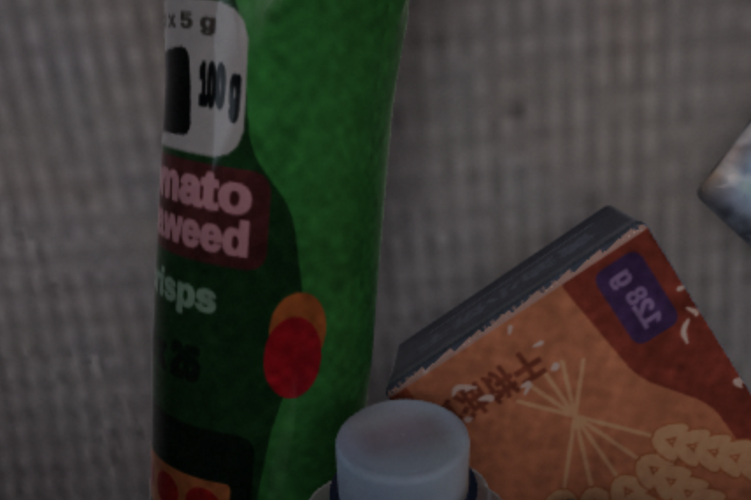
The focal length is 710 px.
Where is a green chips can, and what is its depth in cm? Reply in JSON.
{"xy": [290, 123], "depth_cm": 17.8}
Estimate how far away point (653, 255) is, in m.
0.204
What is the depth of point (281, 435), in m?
0.202
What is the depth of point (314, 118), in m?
0.180
